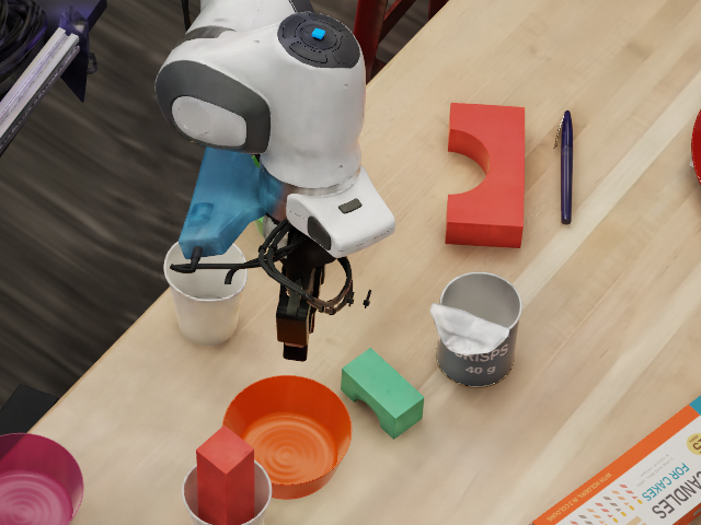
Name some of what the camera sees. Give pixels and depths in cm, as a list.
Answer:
- red arch block [494,210]: 270.4 cm
- grey can [474,301]: 263.4 cm
- green block [371,377]: 258.4 cm
- dark blue pen [564,177]: 276.1 cm

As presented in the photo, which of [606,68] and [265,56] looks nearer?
[265,56]

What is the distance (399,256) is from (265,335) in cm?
16.1

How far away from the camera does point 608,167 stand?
2784 mm

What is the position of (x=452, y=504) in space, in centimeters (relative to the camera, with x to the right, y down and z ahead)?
(9.4, 22.3, 255.0)

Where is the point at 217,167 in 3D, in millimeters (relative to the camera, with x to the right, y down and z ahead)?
(-117, -84, 2443)

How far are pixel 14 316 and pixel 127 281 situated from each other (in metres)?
0.17

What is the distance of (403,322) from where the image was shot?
2668mm

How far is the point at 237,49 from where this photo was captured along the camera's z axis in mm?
2319

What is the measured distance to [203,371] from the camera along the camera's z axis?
8.623ft

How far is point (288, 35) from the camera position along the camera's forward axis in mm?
2298

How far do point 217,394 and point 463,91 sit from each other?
1.461 feet

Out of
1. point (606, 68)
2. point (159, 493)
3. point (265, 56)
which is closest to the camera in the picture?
point (265, 56)

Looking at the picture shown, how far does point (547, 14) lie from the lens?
2901mm

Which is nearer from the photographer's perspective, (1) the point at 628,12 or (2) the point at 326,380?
(2) the point at 326,380

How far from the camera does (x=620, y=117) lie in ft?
9.26

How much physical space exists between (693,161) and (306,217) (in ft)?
1.81

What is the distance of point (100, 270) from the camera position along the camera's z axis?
3.92 meters
